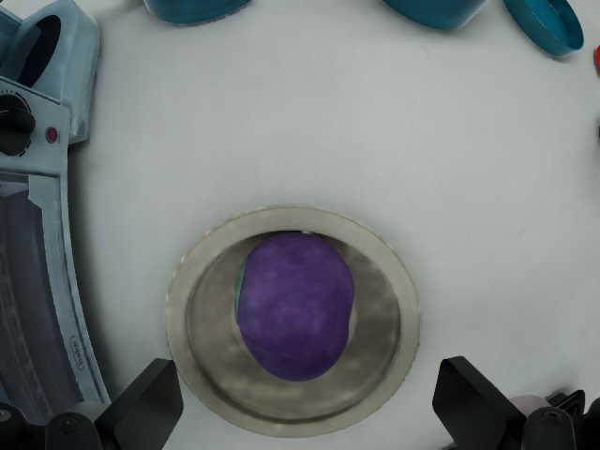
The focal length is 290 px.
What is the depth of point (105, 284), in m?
0.194
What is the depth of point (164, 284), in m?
0.193
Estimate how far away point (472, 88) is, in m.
0.187
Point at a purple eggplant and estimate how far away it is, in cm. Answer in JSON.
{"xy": [283, 283], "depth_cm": 12.6}
